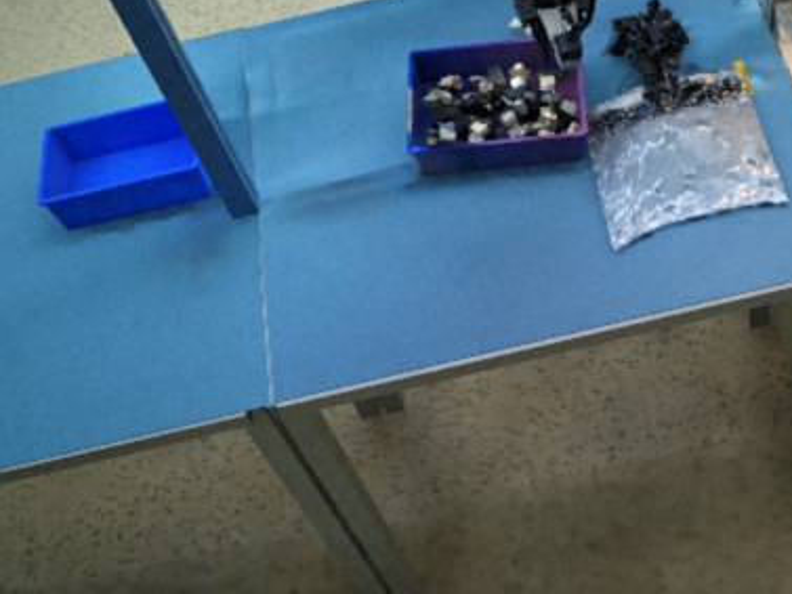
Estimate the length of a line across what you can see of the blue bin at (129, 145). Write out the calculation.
Real span ≈ 16.6 cm
Edges: (106, 113), (130, 216)
Apparent span = √((130 - 106)² + (216 - 113)²) = 106 px
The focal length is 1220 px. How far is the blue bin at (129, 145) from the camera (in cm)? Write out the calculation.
Distance from the camera = focal length × real span / apparent span = 1220 × 16.6 / 106 = 191.1 cm
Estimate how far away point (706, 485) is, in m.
2.29
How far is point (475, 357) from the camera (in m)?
1.57
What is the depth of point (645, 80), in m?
1.79
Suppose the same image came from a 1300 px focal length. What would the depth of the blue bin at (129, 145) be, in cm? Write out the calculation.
Distance from the camera = focal length × real span / apparent span = 1300 × 16.6 / 106 = 203.6 cm
